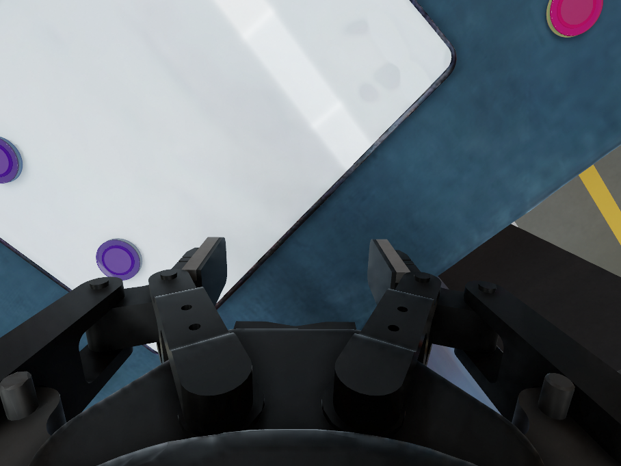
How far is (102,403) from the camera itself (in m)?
0.06

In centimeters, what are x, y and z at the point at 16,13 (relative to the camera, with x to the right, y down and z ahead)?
(-17.4, -13.0, 20.1)

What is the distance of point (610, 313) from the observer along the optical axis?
0.33 metres

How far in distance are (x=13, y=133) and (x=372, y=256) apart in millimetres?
242

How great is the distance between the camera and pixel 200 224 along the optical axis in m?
0.24

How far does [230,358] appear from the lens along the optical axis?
6.2 cm

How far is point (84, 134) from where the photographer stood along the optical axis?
8.74 inches

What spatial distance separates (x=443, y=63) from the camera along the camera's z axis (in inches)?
8.28

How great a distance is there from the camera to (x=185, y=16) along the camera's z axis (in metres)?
0.20

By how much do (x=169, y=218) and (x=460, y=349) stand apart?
0.20 meters

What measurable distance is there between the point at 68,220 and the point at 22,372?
207 mm

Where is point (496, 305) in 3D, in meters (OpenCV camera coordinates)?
(0.052, 0.020, 0.097)

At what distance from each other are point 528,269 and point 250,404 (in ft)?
1.56

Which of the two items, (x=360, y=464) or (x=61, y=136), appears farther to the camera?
(x=61, y=136)

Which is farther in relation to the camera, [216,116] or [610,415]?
[216,116]

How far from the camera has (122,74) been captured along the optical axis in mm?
212

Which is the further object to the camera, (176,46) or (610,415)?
(176,46)
